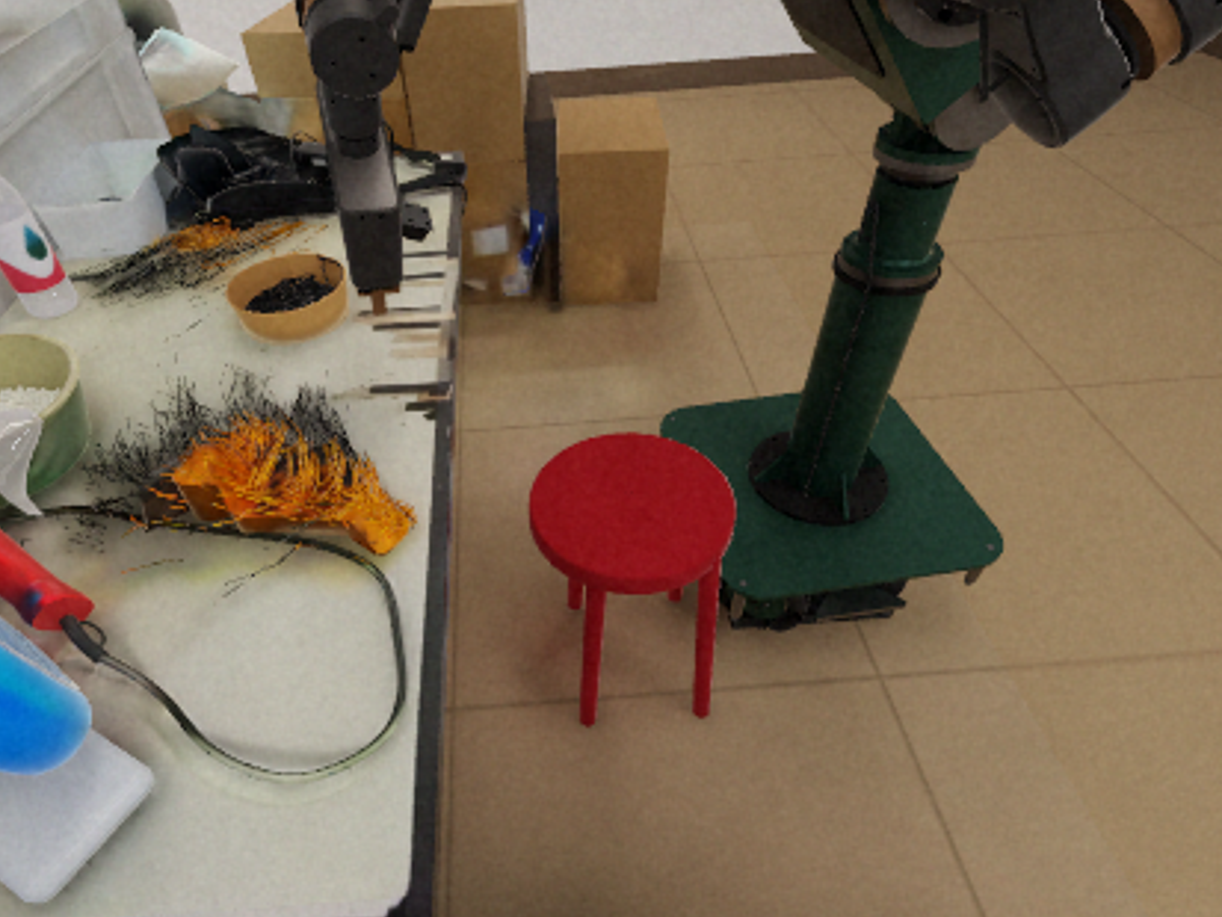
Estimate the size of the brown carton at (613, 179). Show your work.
Real size ≈ 61.1 cm
Edge pixels: (613, 97), (613, 303)
Size in the image = 303 - 97 = 206 px
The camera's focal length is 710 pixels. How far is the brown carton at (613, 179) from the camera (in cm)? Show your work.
Distance = focal length × real size / size in the image = 710 × 61.1 / 206 = 210.6 cm
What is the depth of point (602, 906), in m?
1.096
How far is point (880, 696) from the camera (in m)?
1.310
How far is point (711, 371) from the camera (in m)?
2.004
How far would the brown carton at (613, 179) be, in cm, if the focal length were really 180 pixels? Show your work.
Distance = focal length × real size / size in the image = 180 × 61.1 / 206 = 53.4 cm
